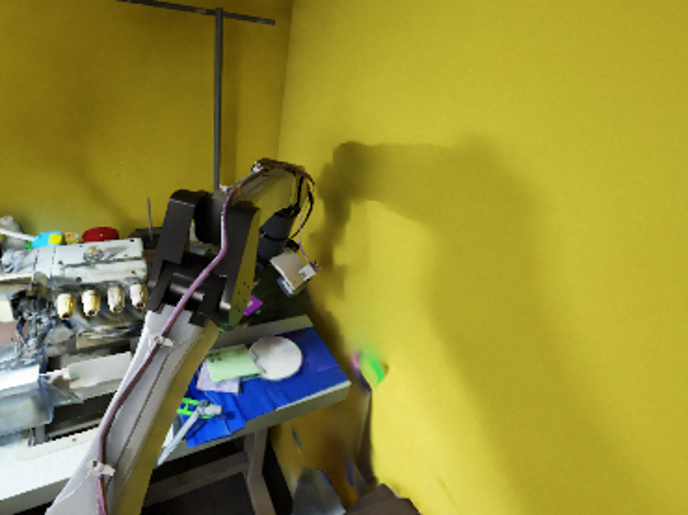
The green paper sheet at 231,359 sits 25 inches from the camera.
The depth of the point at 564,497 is 16 inches.
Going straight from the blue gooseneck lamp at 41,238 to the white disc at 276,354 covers 17 inches.
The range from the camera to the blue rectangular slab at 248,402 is 23 inches.
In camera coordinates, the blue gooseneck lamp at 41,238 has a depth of 20 inches.
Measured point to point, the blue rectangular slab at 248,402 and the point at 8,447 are 13 inches apart.
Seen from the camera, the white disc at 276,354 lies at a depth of 26 inches.
